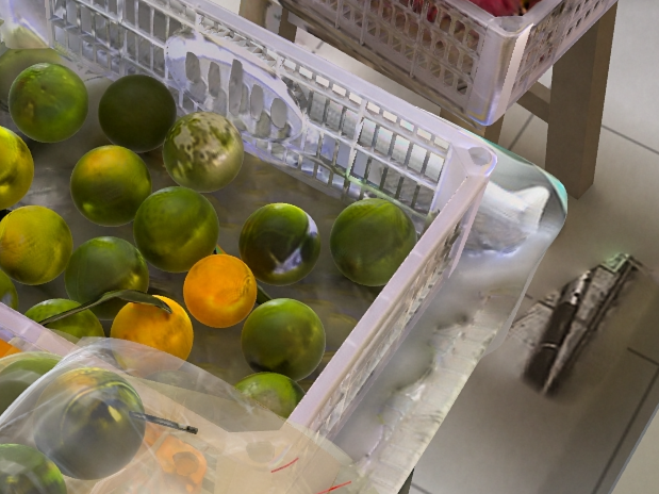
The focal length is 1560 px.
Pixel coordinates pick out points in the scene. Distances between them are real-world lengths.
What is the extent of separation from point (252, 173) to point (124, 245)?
0.474ft

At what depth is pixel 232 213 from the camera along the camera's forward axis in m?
1.17

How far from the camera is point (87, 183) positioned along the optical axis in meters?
1.11

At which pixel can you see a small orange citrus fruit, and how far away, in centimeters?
(215, 300), 107.2 centimeters

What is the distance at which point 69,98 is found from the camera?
115.0 cm

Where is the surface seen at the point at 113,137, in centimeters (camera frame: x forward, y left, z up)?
(116.0, 16.1, 8.1)

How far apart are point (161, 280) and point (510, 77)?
47.7cm

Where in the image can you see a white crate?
(404, 39)

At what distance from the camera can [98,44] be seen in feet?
3.96

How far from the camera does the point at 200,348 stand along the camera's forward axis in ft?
3.60

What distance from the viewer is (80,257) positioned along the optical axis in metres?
1.08

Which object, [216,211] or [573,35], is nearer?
[216,211]

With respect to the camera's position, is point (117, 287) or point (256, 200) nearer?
point (117, 287)

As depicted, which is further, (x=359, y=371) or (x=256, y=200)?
(x=256, y=200)

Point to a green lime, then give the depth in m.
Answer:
(267, 343), 1.047 m

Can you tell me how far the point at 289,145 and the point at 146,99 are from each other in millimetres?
111

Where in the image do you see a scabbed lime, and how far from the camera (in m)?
(195,142), 1.131 m

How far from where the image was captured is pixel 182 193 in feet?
3.61

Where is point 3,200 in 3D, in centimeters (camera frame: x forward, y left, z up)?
(111.7, 23.3, 3.3)

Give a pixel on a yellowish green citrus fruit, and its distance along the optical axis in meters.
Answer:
(122, 181), 1.108 meters

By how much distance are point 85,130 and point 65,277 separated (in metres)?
0.16

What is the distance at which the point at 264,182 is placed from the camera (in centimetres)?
118.3
